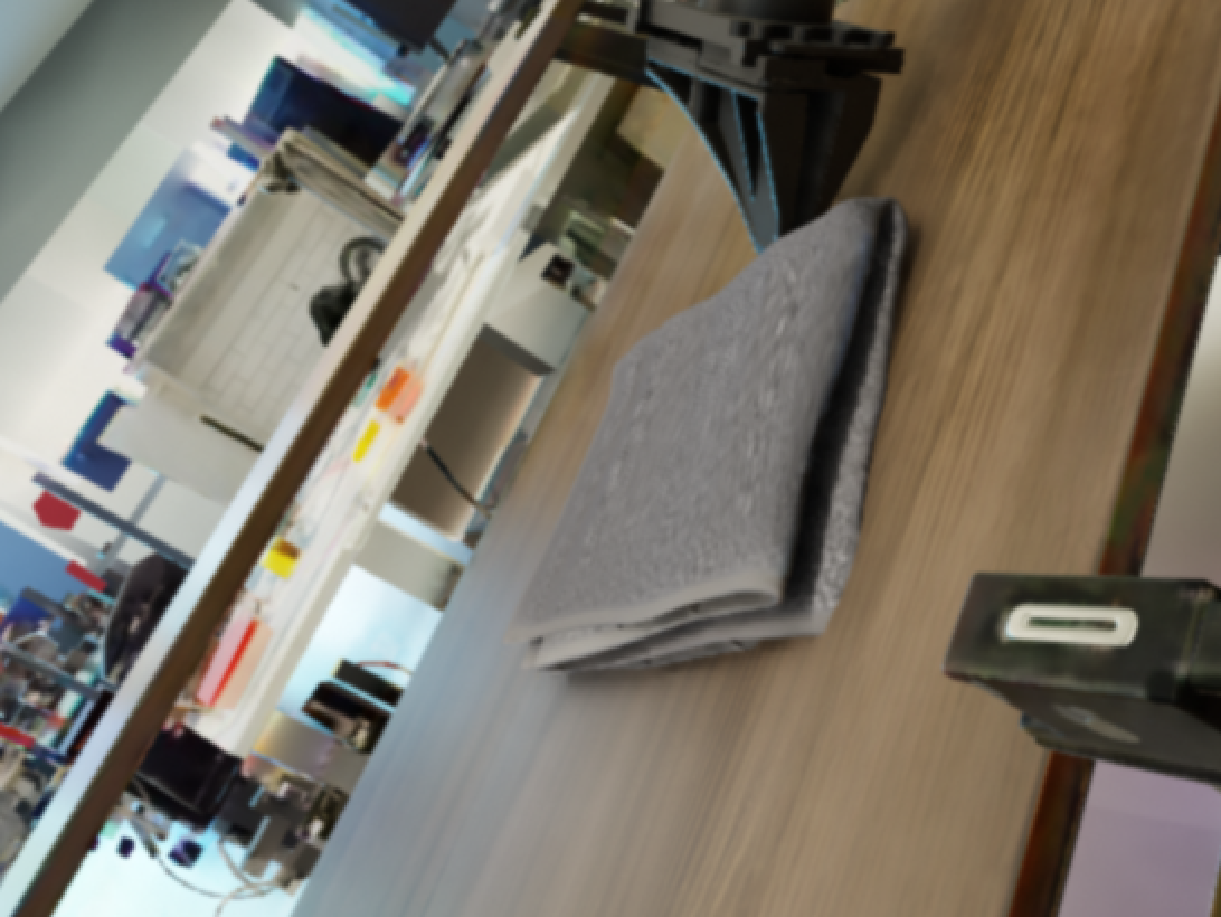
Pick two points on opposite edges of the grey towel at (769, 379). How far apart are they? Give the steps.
Physical size ≈ 18.0 cm
Opposite edges: (651, 666), (843, 201)
Size in pixels = √((843 - 651)² + (666 - 201)²) = 503 px
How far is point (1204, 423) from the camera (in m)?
1.175
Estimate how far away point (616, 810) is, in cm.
36.4
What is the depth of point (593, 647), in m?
0.390
